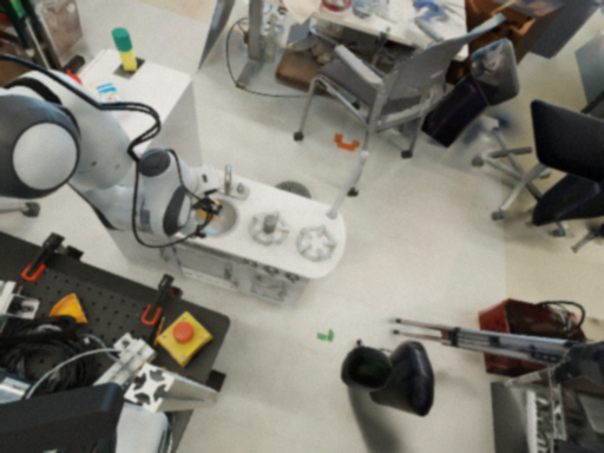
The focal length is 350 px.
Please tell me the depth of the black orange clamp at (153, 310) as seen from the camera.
0.73 m
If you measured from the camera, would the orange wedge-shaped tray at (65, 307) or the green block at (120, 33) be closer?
The orange wedge-shaped tray
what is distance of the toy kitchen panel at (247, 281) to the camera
1.35 m
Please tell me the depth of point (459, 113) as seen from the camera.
2.17 m
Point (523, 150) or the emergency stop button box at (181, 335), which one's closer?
The emergency stop button box at (181, 335)
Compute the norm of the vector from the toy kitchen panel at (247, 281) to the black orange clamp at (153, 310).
0.63 m
